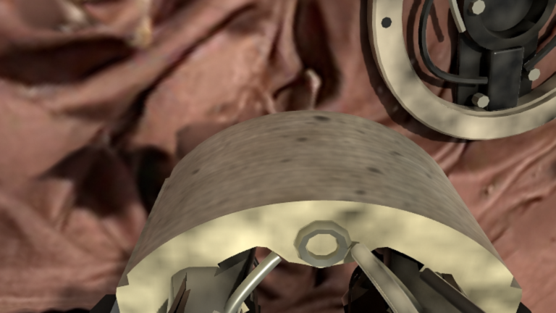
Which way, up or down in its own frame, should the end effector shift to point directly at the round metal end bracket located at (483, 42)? Move up.
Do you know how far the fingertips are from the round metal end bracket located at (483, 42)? About 12.0 centimeters straight-line.
